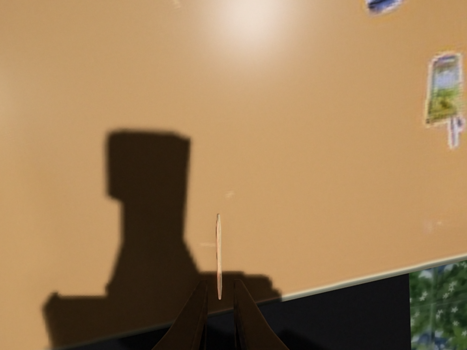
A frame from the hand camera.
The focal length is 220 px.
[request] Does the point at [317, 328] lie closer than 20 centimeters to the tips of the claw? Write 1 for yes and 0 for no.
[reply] 0
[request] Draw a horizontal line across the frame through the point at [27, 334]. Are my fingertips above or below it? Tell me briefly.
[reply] The fingertips appear above the point at [27, 334] in the frame.
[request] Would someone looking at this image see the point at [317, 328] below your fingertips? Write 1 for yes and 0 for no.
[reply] 1.
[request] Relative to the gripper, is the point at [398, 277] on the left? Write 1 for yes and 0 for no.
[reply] 0
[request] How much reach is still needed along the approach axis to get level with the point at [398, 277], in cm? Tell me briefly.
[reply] 14.9 centimeters from the fingertips.
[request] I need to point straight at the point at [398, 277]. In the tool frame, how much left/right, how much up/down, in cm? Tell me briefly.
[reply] Go 22.5 centimeters right and 13.5 centimeters down.
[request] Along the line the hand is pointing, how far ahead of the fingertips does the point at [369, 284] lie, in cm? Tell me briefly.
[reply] 14.9 centimeters.
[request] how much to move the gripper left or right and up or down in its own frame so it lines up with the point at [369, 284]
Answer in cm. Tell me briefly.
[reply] You'd move 18.9 centimeters right and 14.5 centimeters down.
